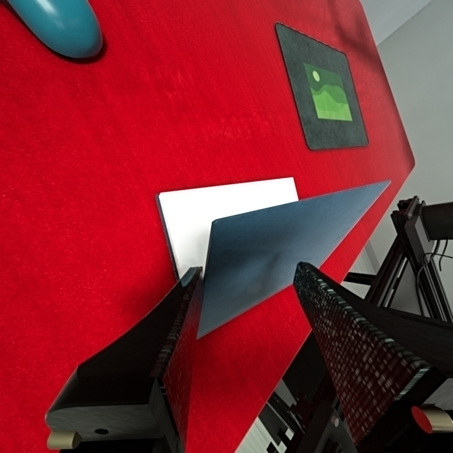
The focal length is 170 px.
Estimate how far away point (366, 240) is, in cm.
40.2
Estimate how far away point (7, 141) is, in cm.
13.7
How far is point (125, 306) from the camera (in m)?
0.163
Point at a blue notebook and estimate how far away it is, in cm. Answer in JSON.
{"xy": [234, 246], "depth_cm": 9.6}
